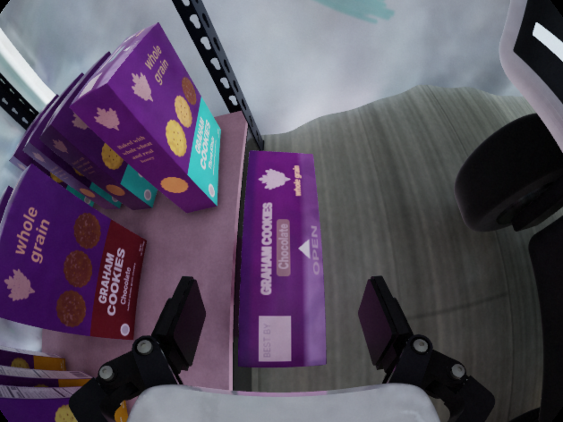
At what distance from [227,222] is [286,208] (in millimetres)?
147

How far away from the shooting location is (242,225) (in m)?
0.29

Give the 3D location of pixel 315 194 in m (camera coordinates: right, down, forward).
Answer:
(0.022, -0.010, 0.149)

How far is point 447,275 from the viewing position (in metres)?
0.26

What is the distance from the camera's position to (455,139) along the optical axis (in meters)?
0.35

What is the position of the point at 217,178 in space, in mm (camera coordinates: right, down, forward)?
(-83, -42, 296)

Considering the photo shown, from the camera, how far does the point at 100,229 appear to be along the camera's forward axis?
8.19 inches

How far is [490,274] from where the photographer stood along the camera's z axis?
0.789 feet

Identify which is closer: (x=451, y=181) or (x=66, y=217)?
(x=66, y=217)

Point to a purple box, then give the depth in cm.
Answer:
(278,276), 12.1 cm

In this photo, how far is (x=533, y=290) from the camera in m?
0.20

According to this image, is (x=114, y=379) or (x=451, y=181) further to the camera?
(x=451, y=181)

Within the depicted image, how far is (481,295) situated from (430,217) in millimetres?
142

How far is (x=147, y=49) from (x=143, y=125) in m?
0.09

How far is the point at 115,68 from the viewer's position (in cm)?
12.4

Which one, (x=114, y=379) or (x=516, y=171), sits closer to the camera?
(x=114, y=379)

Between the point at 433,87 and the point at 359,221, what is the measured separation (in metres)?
0.39

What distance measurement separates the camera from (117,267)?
0.23m
